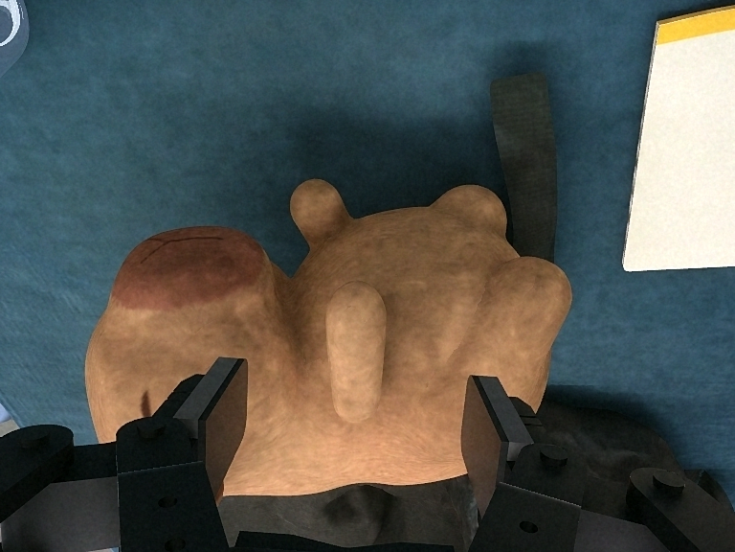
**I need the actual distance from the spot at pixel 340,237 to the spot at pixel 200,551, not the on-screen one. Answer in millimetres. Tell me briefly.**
About 199mm, straight-line.

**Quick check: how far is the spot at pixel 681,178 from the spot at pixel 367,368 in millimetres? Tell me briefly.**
200mm or so.

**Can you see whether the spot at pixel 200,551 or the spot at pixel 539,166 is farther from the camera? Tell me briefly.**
The spot at pixel 539,166 is further.

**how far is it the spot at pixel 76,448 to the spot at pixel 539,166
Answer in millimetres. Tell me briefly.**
I get 229mm.

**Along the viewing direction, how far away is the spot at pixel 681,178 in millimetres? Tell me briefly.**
I'd estimate 296mm.

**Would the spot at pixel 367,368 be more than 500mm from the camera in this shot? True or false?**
false

